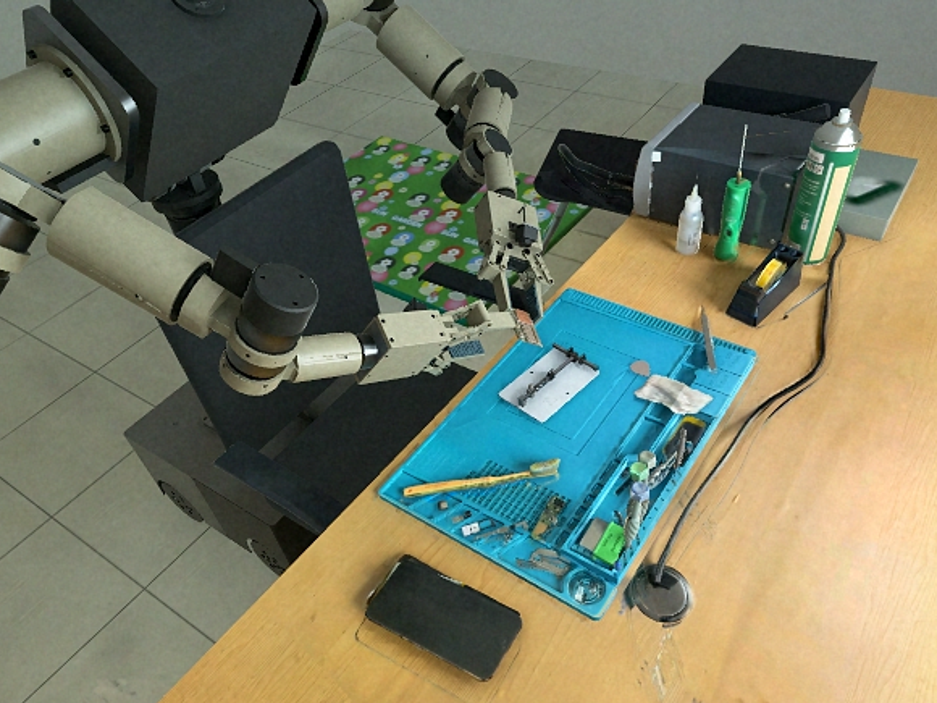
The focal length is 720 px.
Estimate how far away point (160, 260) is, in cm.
59.9
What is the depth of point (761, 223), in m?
1.111
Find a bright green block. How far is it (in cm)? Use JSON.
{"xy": [608, 540], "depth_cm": 78.4}
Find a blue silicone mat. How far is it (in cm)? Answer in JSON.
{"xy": [614, 411], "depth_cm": 92.9}
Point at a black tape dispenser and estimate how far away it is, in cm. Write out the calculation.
Location: (750, 294)
Edges: (736, 319), (801, 250)
Size in the image = √((801 - 736)² + (319 - 250)²) = 95 px
Physical size ≈ 14.0 cm
Depth = focal length × physical size / size in the image = 720 × 14.0 / 95 = 106.1 cm
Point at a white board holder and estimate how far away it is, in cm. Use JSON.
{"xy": [537, 385], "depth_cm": 95.1}
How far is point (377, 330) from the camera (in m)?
0.740
